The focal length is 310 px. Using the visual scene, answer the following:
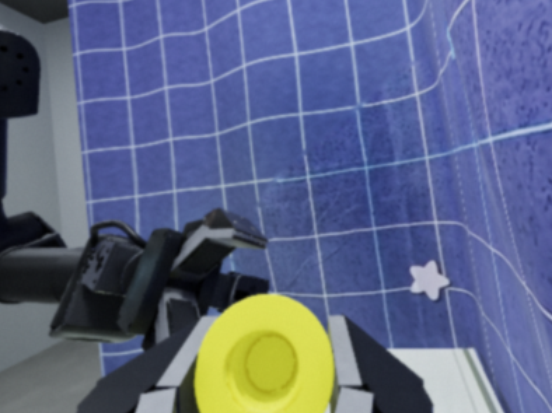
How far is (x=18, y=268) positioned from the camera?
0.453m

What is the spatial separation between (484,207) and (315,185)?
11.47 inches

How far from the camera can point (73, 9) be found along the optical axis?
0.704 meters

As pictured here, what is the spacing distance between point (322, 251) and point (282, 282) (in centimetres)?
10.7

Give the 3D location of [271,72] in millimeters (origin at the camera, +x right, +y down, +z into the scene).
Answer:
(-6, -252, 553)

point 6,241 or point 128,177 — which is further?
point 128,177

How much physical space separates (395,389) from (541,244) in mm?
153

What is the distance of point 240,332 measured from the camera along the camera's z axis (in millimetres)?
99

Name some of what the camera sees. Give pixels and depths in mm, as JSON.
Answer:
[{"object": "yellow threaded column", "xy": [254, 345], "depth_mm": 115}]

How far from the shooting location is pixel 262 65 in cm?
55.8

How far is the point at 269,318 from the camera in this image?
100 millimetres

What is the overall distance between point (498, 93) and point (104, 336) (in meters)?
0.433

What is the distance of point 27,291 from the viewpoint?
0.442 meters

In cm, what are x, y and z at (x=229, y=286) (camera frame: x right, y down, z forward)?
(-4.9, 8.6, 35.3)

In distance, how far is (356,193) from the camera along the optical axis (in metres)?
0.541

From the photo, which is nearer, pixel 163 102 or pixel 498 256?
pixel 498 256

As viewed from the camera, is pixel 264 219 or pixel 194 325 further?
pixel 264 219

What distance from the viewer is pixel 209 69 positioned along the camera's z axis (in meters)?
0.645
